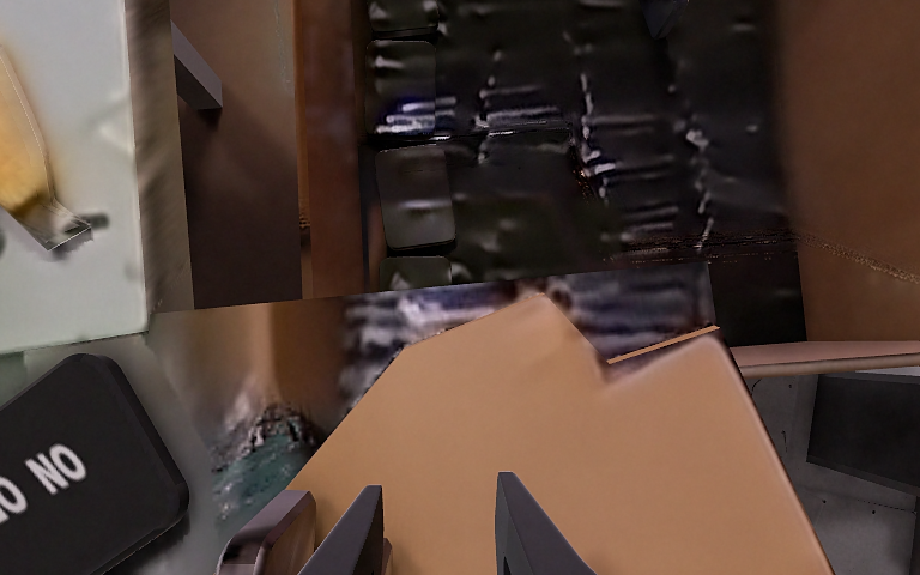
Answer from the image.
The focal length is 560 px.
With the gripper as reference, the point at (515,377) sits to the right.
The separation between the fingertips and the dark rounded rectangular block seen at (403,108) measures 44 centimeters.
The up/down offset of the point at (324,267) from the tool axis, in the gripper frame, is 3 centimeters down.
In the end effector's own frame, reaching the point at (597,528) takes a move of 5 centimeters right, 7 centimeters down and 6 centimeters forward.
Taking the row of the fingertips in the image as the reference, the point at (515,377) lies above it.
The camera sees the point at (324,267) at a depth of 31 centimeters.
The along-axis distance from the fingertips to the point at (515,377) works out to 8 centimeters.
